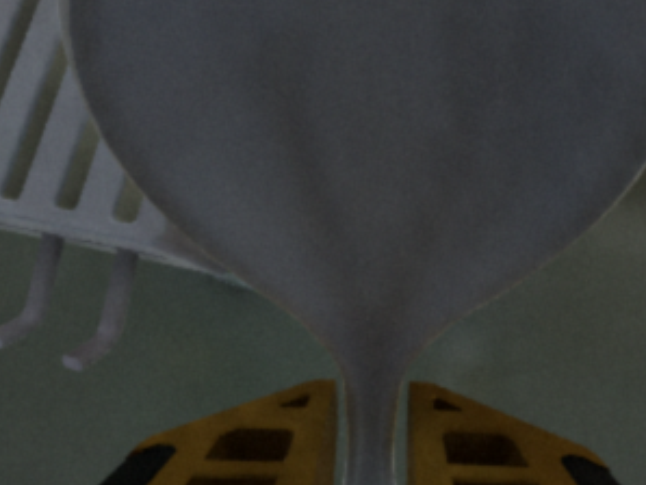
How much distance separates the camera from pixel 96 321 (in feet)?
1.07

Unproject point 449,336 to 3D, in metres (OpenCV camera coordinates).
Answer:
(0.074, 0.054, 0.250)

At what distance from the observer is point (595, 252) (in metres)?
0.24

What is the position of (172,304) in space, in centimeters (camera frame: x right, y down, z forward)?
(-9.1, 4.1, 31.0)

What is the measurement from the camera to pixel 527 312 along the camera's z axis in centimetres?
24.0

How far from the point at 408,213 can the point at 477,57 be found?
2.4cm

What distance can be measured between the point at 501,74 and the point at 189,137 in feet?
0.08

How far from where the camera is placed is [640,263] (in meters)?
0.23

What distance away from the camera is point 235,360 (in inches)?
11.31

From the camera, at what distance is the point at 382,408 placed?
85mm

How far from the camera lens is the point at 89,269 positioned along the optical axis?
1.105ft

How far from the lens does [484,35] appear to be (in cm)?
3.4

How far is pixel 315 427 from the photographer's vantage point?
0.229 ft

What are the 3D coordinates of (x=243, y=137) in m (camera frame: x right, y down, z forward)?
(-0.006, -0.009, 0.044)
